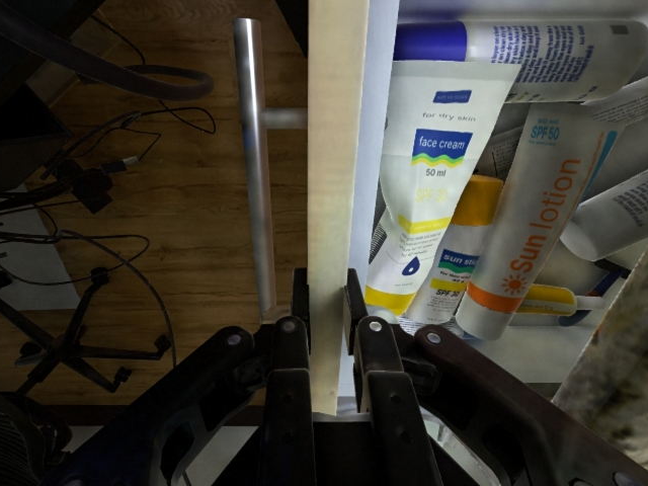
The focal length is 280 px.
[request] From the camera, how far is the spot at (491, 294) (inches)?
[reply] About 7.9 in.
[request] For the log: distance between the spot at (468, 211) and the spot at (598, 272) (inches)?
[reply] About 5.8 in.
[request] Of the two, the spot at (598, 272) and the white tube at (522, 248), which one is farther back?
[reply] The spot at (598, 272).
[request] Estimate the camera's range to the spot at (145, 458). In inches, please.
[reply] About 2.4 in.
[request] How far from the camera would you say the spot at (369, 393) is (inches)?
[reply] About 2.9 in.
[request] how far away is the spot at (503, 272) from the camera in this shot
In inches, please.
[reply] About 7.7 in.
